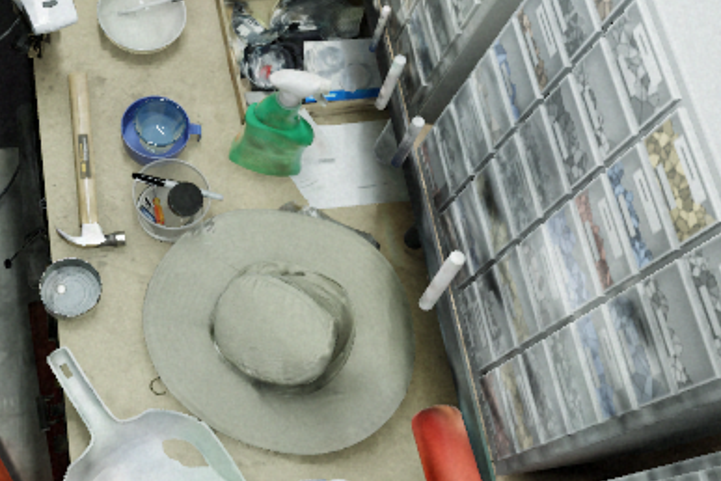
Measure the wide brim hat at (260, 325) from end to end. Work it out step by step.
True span ≈ 39.0 cm
Opposite edges: (143, 296), (413, 364)
Apparent span = √((413 - 143)² + (364 - 296)²) = 278 px
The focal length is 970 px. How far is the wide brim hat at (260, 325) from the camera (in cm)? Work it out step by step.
Distance from the camera = focal length × true span / apparent span = 970 × 39.0 / 278 = 136.1 cm
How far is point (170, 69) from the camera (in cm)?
157.6
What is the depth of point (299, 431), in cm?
132.9
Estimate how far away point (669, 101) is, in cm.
57.1
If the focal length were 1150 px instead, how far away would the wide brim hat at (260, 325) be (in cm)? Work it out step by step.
Distance from the camera = focal length × true span / apparent span = 1150 × 39.0 / 278 = 161.3 cm
